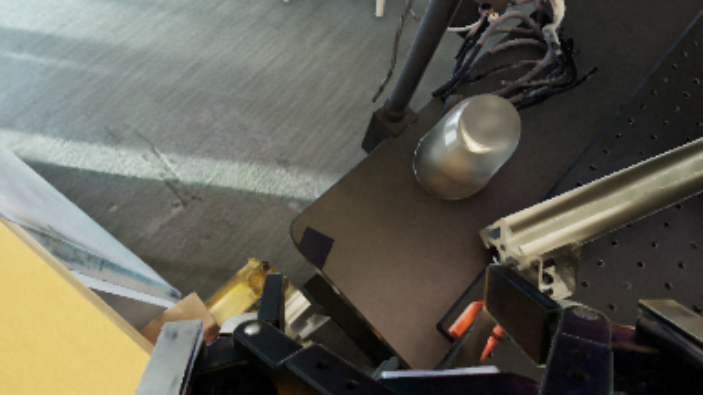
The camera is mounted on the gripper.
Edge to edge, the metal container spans 62mm.
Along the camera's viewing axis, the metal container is 285mm out.
